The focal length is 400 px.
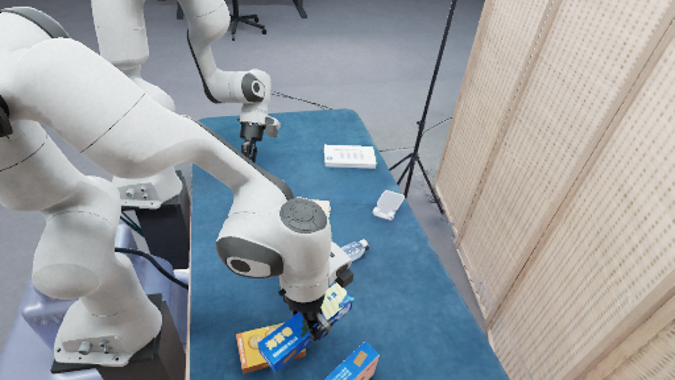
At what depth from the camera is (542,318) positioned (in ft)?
4.419

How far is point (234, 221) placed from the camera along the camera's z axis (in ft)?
2.012

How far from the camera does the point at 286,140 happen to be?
5.189 feet

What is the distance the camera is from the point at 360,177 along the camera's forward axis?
56.87 inches

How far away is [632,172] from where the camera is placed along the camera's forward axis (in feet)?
3.319

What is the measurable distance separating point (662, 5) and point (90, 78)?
4.100ft

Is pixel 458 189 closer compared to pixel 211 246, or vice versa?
pixel 211 246

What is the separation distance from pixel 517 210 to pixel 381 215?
2.178 feet

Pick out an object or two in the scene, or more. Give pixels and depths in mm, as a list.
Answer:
- black tripod (414, 156): 2214 mm
- slim blue cookie box (281, 339): 777 mm
- white box (351, 158): 1489 mm
- white phone stand (389, 199): 1292 mm

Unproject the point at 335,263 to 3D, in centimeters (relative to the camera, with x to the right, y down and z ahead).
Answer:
(-0.3, 12.8, 69.6)

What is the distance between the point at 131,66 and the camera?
39.56 inches

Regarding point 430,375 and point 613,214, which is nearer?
point 430,375

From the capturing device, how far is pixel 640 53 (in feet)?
3.425

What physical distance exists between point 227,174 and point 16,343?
1149 millimetres

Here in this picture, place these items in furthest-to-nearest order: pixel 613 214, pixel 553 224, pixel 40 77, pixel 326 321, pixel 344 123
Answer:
pixel 344 123
pixel 553 224
pixel 613 214
pixel 326 321
pixel 40 77

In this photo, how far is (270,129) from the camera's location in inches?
50.42

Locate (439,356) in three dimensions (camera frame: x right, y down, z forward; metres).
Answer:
(0.246, 0.402, 0.959)

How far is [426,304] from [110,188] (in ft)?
2.638
